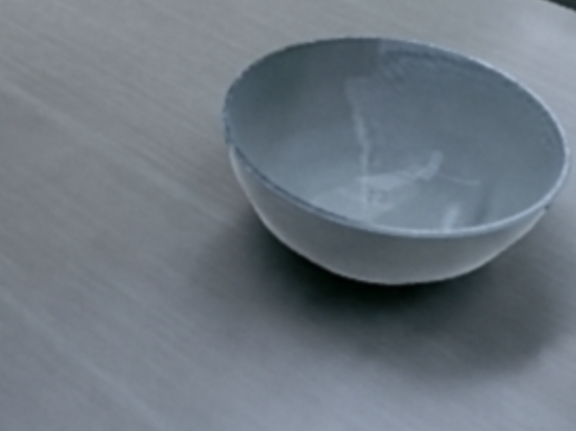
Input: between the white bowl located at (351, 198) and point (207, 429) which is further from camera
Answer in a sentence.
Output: I think the white bowl located at (351, 198).
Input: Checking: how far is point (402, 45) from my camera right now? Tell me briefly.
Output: Roughly 401 mm from the viewpoint.
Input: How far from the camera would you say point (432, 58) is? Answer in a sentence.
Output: The depth is 400 mm.
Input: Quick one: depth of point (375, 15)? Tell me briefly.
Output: About 522 mm from the camera.
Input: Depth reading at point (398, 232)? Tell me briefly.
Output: Maybe 307 mm.
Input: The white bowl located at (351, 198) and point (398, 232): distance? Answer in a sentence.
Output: That's roughly 86 mm.
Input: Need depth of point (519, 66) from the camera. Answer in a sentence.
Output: Its depth is about 491 mm.
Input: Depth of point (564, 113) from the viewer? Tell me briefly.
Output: 461 mm, roughly.
